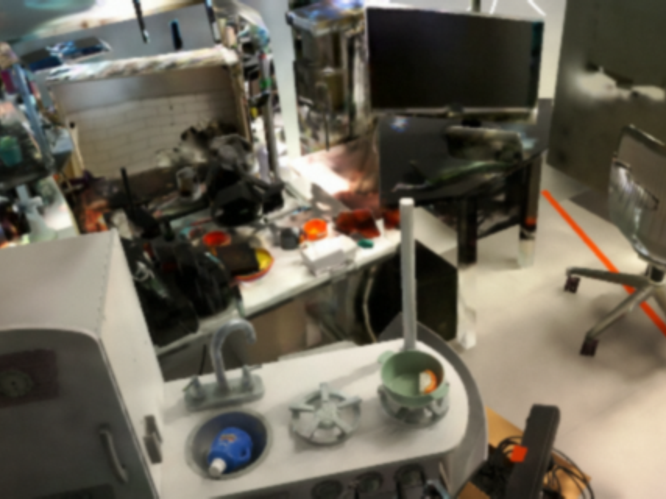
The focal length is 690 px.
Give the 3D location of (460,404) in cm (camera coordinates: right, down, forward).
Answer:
(24.2, 29.3, 129.8)

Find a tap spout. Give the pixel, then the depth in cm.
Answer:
[250,339], 134.2 cm

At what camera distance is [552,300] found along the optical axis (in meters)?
2.876

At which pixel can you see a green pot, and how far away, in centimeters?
[407, 376], 132.0 centimeters

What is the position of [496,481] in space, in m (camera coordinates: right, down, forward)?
(0.438, 0.620, 1.838)

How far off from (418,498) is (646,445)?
4.330ft

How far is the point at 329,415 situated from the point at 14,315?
0.580 metres

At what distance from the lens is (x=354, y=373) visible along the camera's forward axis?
4.549 feet

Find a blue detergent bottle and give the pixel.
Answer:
(225,448)

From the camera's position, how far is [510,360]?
260.5 centimetres

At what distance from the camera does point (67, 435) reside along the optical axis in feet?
3.408

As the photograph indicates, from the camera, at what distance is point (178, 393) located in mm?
1379

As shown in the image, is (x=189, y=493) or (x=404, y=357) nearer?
(x=189, y=493)

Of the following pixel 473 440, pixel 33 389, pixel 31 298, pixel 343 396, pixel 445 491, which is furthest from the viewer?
pixel 473 440

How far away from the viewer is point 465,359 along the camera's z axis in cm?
262.5

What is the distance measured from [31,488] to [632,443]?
189.9cm

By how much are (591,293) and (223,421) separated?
2040 millimetres

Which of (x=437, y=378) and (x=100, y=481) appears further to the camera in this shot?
(x=437, y=378)

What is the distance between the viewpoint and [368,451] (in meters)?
1.226

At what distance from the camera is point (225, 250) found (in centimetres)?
211.4
